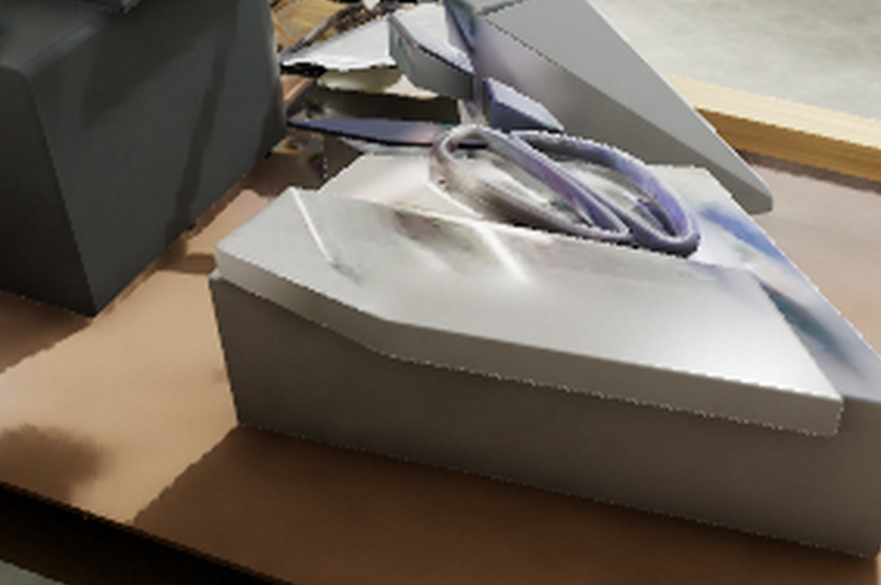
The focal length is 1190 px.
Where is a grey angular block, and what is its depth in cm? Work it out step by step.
Pixel: (294, 253)
Endpoints: (215, 248), (811, 357)
Apparent span = √((811 − 215)² + (357 − 248)²) = 606 px
Actual span ≈ 21.9 cm
Distance = focal length × actual span ÷ apparent span = 1190 × 21.9 ÷ 606 = 43.0 cm
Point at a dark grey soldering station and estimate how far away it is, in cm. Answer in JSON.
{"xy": [129, 104], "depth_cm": 55.7}
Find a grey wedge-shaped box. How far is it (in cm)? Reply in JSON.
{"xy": [533, 51], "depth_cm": 57.1}
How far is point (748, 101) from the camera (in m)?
0.723
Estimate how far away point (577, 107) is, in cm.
58.7
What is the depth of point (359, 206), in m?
0.466
